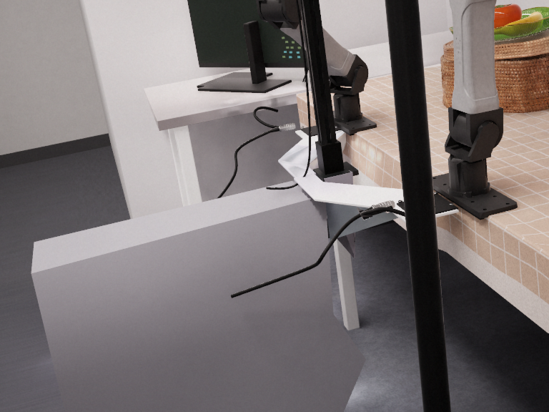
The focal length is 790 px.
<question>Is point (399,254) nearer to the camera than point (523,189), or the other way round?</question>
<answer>Point (523,189).</answer>
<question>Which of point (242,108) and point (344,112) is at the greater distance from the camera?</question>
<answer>Looks like point (242,108).</answer>
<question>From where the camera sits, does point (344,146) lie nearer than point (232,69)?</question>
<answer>Yes.</answer>
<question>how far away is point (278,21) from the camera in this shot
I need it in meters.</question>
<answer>About 1.69 m from the camera.</answer>
